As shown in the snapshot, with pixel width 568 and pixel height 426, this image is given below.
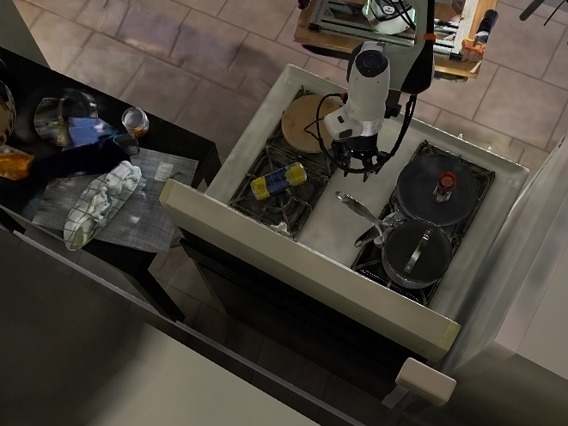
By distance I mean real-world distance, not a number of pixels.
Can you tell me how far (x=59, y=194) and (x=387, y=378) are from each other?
3.849 ft

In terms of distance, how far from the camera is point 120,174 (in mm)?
2077

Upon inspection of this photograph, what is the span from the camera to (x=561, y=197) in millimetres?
1247

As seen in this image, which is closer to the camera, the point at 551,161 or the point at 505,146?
the point at 551,161

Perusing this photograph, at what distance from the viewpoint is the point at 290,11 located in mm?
3234

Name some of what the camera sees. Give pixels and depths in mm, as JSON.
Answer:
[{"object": "lid", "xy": [424, 258], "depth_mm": 1694}, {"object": "crumpled white cloth", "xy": [76, 237], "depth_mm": 2024}, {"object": "grate", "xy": [306, 203], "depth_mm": 1869}, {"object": "blue sheet", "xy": [88, 133], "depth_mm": 2179}]

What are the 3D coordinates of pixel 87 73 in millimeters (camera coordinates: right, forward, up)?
(-929, 3179, 659)

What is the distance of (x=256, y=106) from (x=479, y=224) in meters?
1.45

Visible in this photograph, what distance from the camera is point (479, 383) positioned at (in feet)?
4.76

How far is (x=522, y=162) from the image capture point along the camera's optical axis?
289.8cm

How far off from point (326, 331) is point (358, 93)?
0.76 metres

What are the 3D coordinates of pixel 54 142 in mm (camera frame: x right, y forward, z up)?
(-750, 2189, 232)

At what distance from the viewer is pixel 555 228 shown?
1.20 metres

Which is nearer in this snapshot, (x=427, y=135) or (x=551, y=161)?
(x=551, y=161)

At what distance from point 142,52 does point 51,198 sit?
4.198ft

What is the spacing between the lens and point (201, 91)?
3.11 metres

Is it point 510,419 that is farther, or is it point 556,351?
point 510,419

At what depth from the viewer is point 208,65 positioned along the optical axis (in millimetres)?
3155
